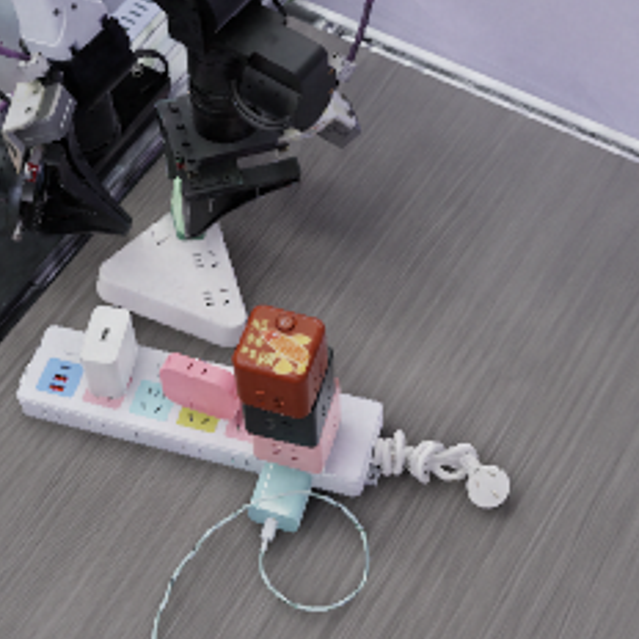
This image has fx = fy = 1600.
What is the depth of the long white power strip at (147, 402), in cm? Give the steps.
Actual span ≈ 8.3 cm
Opposite edges: (137, 443), (161, 350)
Span in pixels = √((161 − 137)² + (443 − 350)²) = 96 px
Distance from the camera = focal length × actual span ÷ span in pixels = 1600 × 8.3 ÷ 96 = 138.3 cm
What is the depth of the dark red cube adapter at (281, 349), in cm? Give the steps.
Actual span ≈ 7.6 cm
Opposite edges: (265, 409), (293, 311)
Span in pixels = √((293 − 265)² + (409 − 311)²) = 102 px
Distance from the camera = focal length × actual span ÷ span in pixels = 1600 × 7.6 ÷ 102 = 119.2 cm
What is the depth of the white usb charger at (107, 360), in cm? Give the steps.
Actual span ≈ 7.5 cm
Opposite edges: (101, 396), (116, 308)
Span in pixels = √((116 − 101)² + (396 − 308)²) = 89 px
Distance from the camera = focal length × actual span ÷ span in pixels = 1600 × 7.5 ÷ 89 = 134.8 cm
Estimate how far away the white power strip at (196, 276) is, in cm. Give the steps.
Actual span ≈ 11.2 cm
Opposite edges: (121, 248), (239, 292)
Span in pixels = √((239 − 121)² + (292 − 248)²) = 126 px
Distance from the camera = focal length × actual span ÷ span in pixels = 1600 × 11.2 ÷ 126 = 142.2 cm
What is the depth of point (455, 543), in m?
1.285
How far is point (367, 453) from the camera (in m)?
1.303
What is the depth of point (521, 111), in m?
1.567
